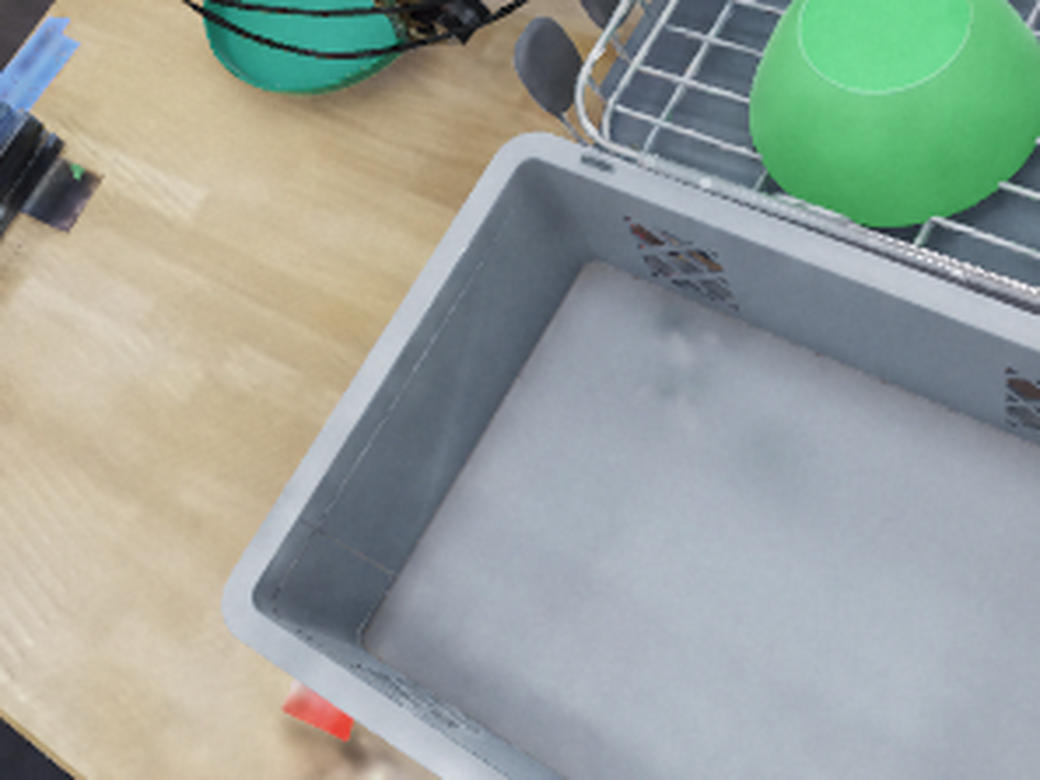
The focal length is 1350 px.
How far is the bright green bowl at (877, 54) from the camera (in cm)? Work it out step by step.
Actual size: about 14.4 cm
Edge pixels: (774, 30), (1028, 157)
Size in pixels = sqrt((1028 - 774)^2 + (157 - 30)^2) = 284 px
Distance = focal length * actual size / size in pixels = 1350 * 14.4 / 284 = 68.5 cm
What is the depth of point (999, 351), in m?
0.59
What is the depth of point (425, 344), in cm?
68.6
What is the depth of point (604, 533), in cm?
71.9
